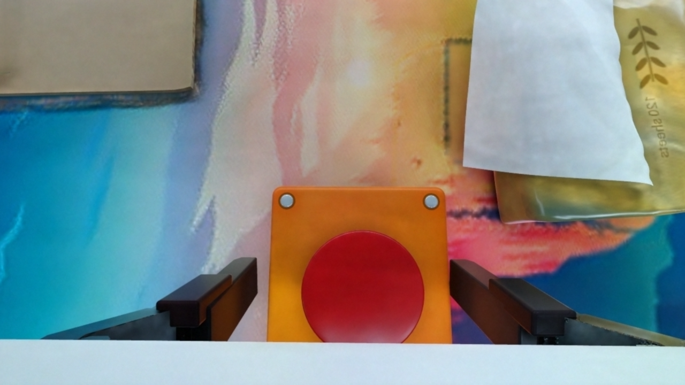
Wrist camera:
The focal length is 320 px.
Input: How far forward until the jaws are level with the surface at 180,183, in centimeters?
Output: 5.6 centimeters forward.
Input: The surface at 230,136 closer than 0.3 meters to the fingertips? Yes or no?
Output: yes
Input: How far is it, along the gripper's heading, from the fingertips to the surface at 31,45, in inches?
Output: Looks like 2.5 inches.
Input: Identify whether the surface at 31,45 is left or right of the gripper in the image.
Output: Left, no doubt.
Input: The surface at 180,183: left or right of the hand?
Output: left
